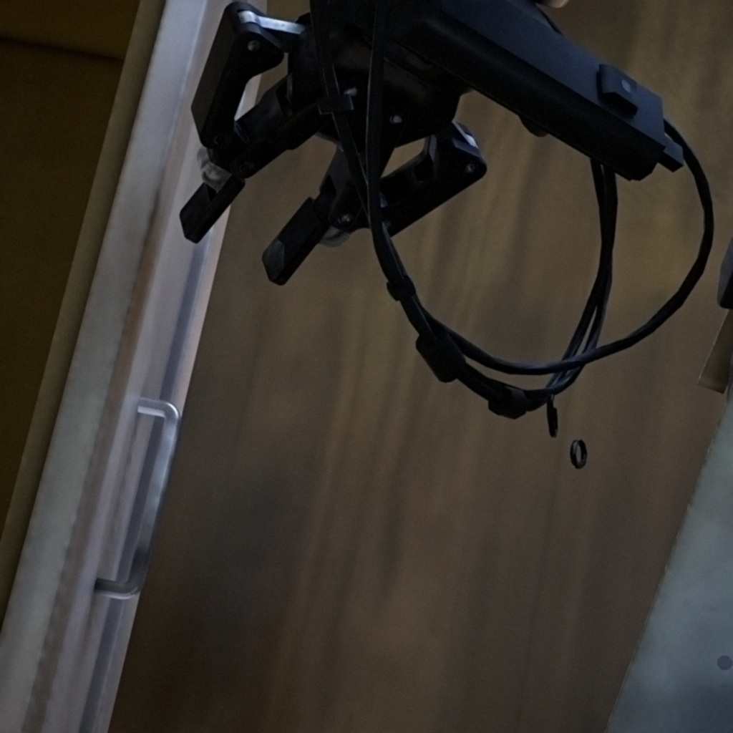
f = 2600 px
I need to know which is nearer the camera, the spot at pixel (510, 457) or the spot at pixel (202, 36). Reply in plain English.
The spot at pixel (202, 36) is the nearer one.
How distant is the spot at pixel (621, 25) from the spot at pixel (336, 253)? Reply in plain English.
They're about 1 ft apart.
Please determine how far apart the spot at pixel (565, 246) and the spot at pixel (202, 36) are. Reply in plain English.
It comes to 3 ft.
please estimate depth for the spot at pixel (250, 256)
Reply in plain English.
6 ft, roughly.
3 ft — is the spot at pixel (621, 25) closer than that to the camera? Yes or no?
No
So how far away from us is the spot at pixel (565, 246) in this picture? Reply in plain English.
Its depth is about 6 ft.
Depth of the spot at pixel (410, 237) from the viewer? Reply in plain English.
Its depth is about 6 ft.
What distance separates the spot at pixel (336, 253) from the camera? Reply in plain English.
Around 6 ft.
